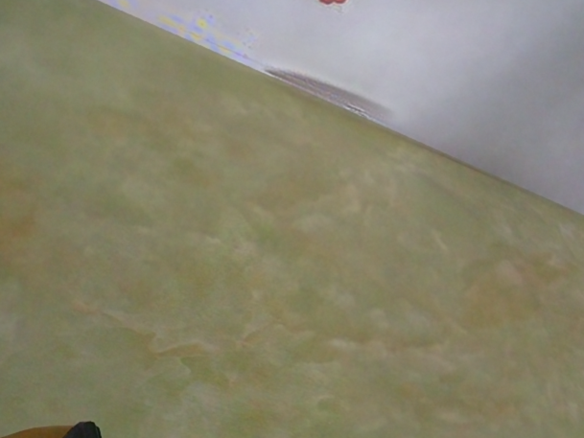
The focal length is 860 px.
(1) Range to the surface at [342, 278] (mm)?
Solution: Close to 479 millimeters.
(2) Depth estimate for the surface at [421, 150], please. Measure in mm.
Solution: About 584 millimeters from the camera.
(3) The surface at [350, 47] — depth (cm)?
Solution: Roughly 54.1 centimeters from the viewpoint.
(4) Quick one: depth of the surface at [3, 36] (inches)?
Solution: That's 19.0 inches.
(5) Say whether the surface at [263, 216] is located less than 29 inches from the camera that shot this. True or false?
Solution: true
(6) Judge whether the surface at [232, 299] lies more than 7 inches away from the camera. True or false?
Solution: true
